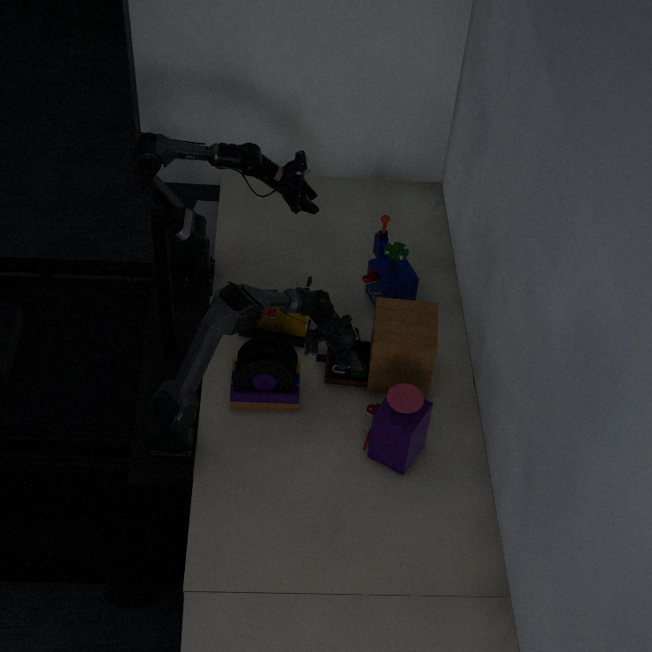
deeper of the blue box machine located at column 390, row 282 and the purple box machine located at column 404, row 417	the blue box machine
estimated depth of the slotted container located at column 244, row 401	2.48 meters
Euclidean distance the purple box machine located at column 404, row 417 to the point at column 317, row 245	0.78 meters
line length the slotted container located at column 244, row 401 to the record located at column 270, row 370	0.11 meters
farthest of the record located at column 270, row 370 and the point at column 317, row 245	the point at column 317, row 245
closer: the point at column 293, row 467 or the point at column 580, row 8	the point at column 580, row 8
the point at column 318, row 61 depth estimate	2.84 meters
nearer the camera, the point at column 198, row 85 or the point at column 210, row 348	the point at column 210, row 348
